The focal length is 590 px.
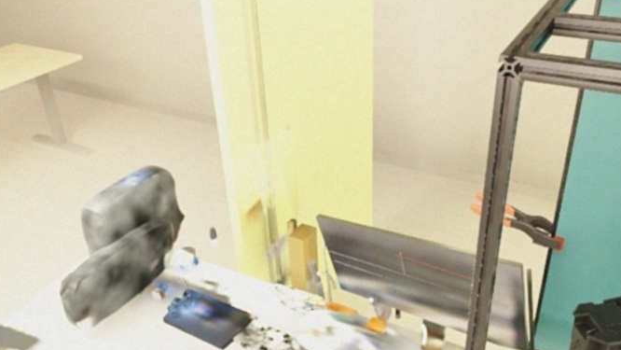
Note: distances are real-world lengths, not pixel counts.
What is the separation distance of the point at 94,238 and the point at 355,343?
793mm

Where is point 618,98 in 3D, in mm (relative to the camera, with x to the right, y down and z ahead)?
(614, -152, 1162)

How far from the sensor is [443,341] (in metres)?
1.494

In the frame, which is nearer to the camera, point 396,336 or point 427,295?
point 427,295

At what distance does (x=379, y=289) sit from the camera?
1510mm

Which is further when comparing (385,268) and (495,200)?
(385,268)

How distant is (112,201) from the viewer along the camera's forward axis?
1695mm

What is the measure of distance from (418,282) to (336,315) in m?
0.334

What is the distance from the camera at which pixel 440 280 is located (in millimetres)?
1393

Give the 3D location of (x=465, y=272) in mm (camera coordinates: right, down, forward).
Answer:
(357, 223, 1344)

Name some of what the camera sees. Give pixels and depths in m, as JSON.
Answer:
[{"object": "flat rectangular panel", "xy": [445, 280], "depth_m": 1.386}]

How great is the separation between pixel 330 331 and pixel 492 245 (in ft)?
3.594

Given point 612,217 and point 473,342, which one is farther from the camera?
point 612,217

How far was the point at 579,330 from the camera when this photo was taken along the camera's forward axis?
0.965m

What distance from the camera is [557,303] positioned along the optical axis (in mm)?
1446

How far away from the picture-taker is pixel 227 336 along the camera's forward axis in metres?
1.637

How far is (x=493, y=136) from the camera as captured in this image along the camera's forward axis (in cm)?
53.4

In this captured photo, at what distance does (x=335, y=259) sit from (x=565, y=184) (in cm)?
59.3
